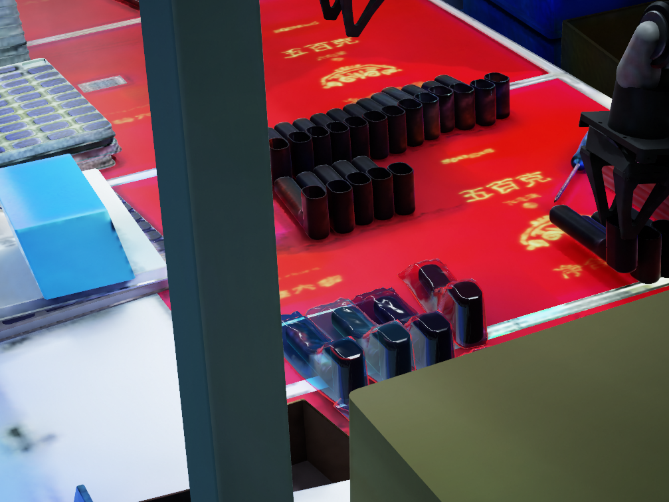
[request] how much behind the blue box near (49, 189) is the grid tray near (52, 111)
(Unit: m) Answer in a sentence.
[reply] Relative to the blue box near (49, 189), the grid tray near (52, 111) is further back by 0.34 metres.
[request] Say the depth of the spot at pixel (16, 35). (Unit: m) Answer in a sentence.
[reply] From the lens, the spot at pixel (16, 35) is about 2.04 metres away.
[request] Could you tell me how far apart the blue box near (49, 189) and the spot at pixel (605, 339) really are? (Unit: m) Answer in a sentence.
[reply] The segment joining the blue box near (49, 189) and the spot at pixel (605, 339) has a length of 1.01 metres.
